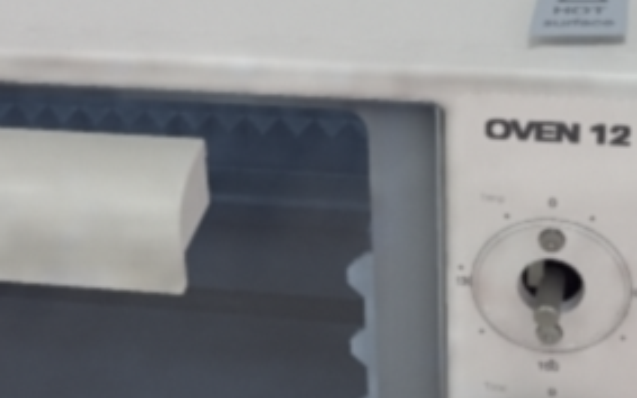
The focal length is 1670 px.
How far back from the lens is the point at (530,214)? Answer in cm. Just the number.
37.6

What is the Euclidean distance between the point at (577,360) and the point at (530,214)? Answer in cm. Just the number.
4.1

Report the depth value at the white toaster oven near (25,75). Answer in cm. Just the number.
38.4

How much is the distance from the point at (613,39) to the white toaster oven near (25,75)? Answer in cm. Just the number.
13.4

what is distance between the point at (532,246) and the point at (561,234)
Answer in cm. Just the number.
0.8

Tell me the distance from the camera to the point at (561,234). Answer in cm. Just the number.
37.6

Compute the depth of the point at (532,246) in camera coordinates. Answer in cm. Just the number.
38.0

